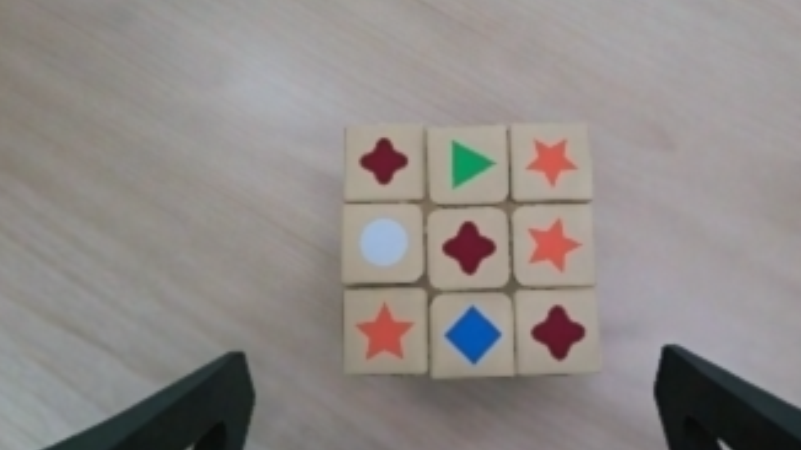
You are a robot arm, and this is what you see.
true width of the wooden puzzle cube @ 455,237	2.2 inches
depth at the wooden puzzle cube @ 455,237	4.6 inches
